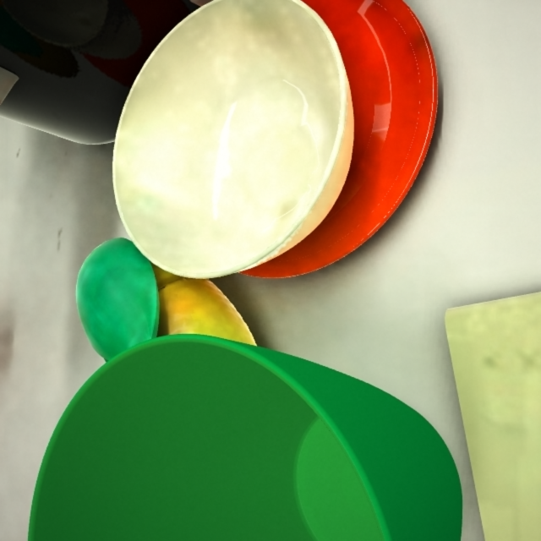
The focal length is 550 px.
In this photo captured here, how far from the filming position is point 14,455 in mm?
245

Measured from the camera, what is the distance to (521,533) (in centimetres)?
12.3

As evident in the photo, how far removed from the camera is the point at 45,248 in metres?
0.25

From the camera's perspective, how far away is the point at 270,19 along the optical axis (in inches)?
6.24

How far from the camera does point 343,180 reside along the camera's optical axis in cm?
14.8

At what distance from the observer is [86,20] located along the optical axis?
168 mm

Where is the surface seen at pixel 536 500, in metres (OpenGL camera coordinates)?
(0.059, -0.051, -0.123)

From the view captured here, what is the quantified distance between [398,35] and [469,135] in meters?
0.04

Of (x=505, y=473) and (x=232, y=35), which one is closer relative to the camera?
(x=505, y=473)

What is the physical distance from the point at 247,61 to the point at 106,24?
46mm

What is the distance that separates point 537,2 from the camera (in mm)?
147

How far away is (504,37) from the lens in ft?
0.49

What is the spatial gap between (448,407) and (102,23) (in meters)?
0.15

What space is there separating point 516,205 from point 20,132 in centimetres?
24.1

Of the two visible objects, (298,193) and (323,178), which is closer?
(323,178)

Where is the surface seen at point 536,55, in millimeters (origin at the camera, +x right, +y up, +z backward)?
(70, 57, -145)

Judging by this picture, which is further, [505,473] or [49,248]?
[49,248]
